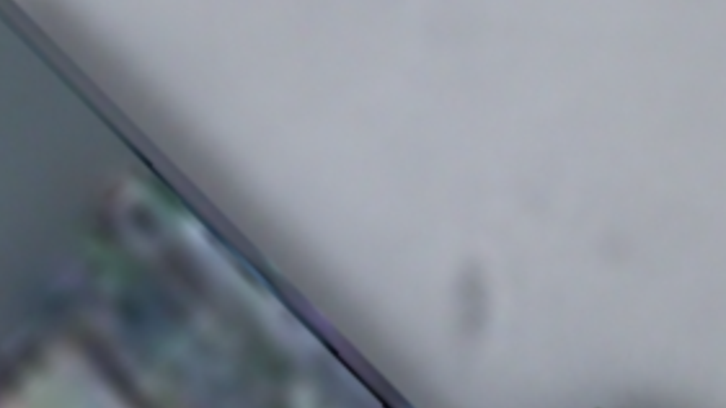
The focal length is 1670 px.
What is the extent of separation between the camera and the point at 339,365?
9.0cm

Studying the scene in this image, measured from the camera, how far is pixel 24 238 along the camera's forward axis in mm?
91

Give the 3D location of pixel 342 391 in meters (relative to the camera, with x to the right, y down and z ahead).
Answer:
(-0.001, 0.010, 0.090)

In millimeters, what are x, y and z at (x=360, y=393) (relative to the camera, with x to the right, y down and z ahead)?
(0, 10, 90)

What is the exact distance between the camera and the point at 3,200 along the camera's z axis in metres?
0.09

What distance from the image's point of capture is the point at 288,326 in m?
0.09

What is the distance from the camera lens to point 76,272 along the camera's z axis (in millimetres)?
91

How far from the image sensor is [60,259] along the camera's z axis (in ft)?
0.30

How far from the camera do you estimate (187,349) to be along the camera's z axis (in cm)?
9.1

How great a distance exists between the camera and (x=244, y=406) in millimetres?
91

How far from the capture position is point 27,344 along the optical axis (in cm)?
9.2

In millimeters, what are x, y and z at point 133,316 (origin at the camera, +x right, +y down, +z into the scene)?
(-12, 6, 91)
